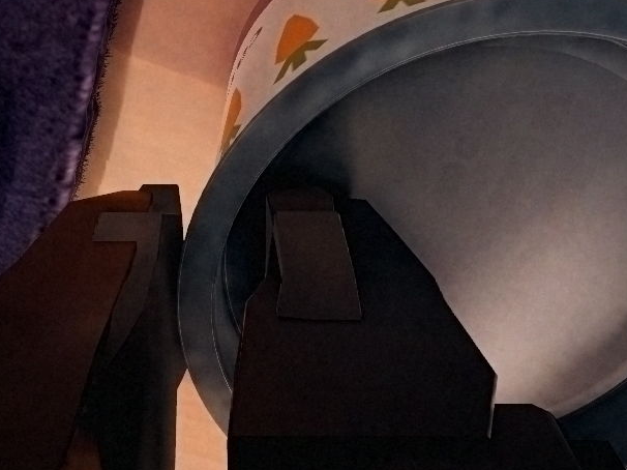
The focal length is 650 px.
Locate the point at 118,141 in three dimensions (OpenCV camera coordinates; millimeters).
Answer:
(-46, -22, 151)

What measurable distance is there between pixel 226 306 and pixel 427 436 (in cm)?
4.5

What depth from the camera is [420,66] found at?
0.07 meters

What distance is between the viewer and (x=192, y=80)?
0.14 m

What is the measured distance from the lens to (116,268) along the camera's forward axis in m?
0.05

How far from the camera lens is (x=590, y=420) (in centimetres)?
9.0

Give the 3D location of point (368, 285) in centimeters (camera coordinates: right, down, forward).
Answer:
(0.4, 0.4, 5.1)

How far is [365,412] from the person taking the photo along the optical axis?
0.04 metres

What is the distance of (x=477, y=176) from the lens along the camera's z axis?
2.87 inches

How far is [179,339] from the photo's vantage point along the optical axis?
0.231 ft

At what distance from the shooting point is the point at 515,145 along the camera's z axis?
0.234ft

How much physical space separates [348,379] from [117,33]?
0.390 feet

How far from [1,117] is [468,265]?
0.10 m

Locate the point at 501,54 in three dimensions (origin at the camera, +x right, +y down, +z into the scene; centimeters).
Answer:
(1.9, -1.8, 6.6)

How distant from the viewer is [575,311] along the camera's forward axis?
8.3 centimetres

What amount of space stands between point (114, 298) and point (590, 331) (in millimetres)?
61

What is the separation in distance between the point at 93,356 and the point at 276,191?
2.8cm

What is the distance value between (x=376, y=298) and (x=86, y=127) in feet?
0.34
